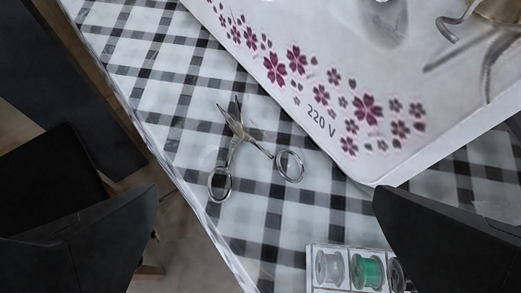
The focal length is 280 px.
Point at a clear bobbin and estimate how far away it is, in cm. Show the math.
Pixel: (332, 265)
Endpoints: (328, 283), (331, 254)
Size in the image = √((331 − 328)² + (283 − 254)²) = 29 px
Actual size ≈ 1.6 cm
Depth = focal length × actual size / size in the image = 280 × 1.6 / 29 = 15.4 cm
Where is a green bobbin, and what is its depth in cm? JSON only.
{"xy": [374, 274], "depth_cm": 15.2}
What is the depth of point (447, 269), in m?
0.07
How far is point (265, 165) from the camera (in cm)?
20.1
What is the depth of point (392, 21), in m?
0.11
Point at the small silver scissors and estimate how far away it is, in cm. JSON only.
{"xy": [238, 126], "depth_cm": 20.8}
